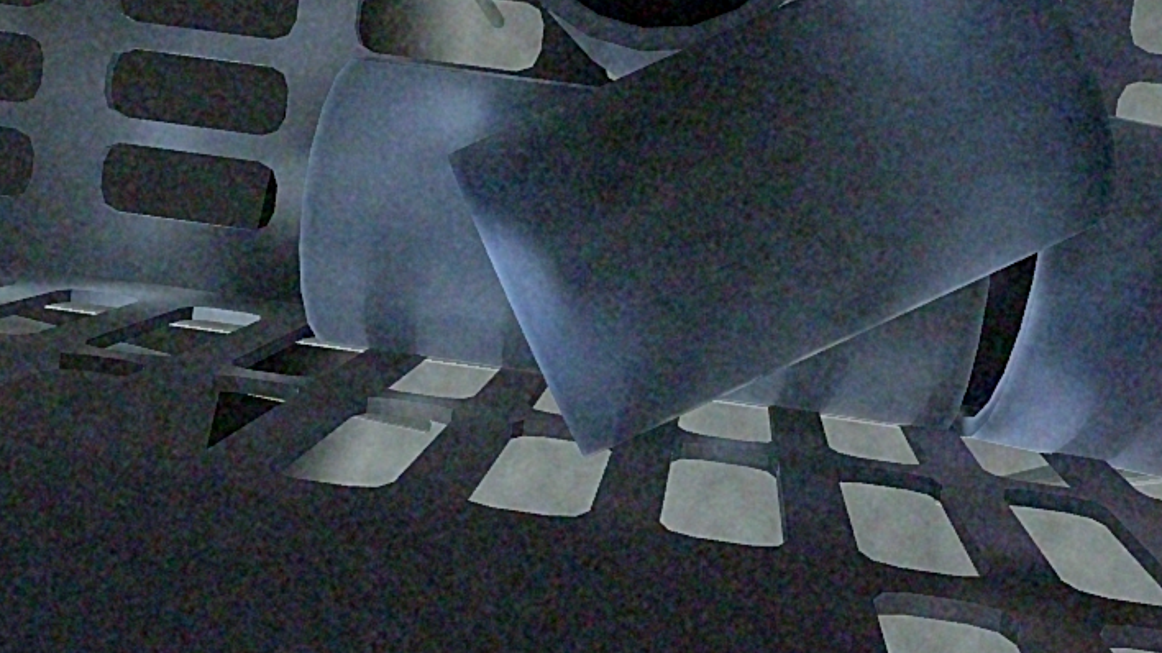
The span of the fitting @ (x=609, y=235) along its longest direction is 6.4 centimetres.
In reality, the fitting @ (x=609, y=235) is 3.6 centimetres wide.
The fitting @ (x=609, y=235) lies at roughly 14.2 centimetres from the camera.
